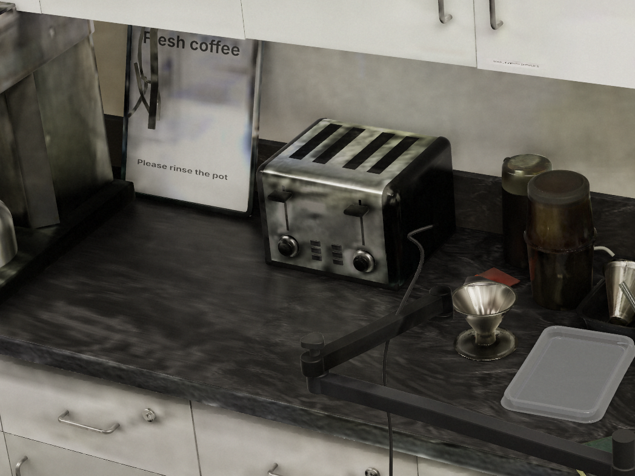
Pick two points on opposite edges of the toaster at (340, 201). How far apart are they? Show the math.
Real span ≈ 35.3 cm
Endpoints: (257, 188), (455, 219)
Span in pixels = √((455 − 257)² + (219 − 188)²) = 200 px
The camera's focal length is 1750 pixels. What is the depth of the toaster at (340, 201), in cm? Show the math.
Distance from the camera = focal length × real span ÷ span in pixels = 1750 × 35.3 ÷ 200 = 308.9 cm
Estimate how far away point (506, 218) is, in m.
2.91
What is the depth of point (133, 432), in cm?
284.4
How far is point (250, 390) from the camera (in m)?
2.67
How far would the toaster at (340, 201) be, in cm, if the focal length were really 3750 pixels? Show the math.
Distance from the camera = focal length × real span ÷ span in pixels = 3750 × 35.3 ÷ 200 = 661.9 cm
